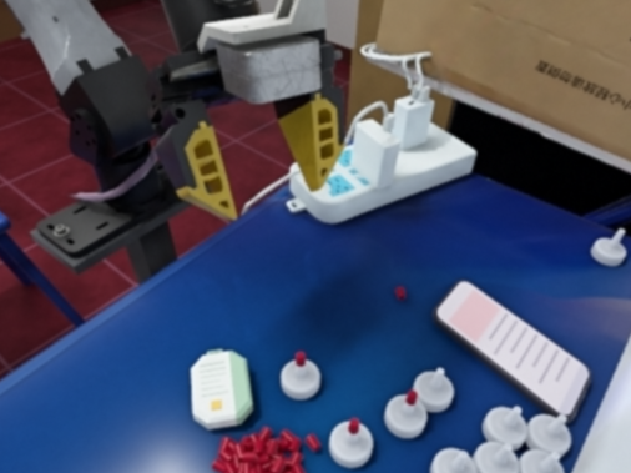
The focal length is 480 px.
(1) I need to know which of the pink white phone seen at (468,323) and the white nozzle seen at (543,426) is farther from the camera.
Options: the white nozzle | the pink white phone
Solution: the pink white phone
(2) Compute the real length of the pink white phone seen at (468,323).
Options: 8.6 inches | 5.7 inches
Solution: 5.7 inches
